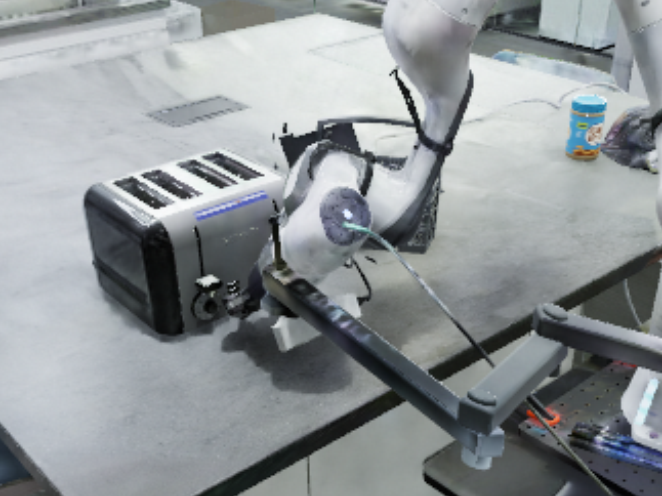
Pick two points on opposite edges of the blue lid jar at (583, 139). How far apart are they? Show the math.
Actual size: about 9.9 cm
Opposite edges: (581, 159), (587, 112)
Size in the image = sqrt((587 - 581)^2 + (159 - 112)^2) = 47 px
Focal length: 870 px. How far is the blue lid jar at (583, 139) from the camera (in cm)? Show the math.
Distance from the camera = focal length * actual size / size in the image = 870 * 9.9 / 47 = 183.3 cm
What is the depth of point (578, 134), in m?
1.87
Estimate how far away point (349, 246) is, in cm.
105.2
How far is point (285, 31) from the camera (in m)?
2.88
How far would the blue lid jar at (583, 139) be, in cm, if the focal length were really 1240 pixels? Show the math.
Distance from the camera = focal length * actual size / size in the image = 1240 * 9.9 / 47 = 261.2 cm
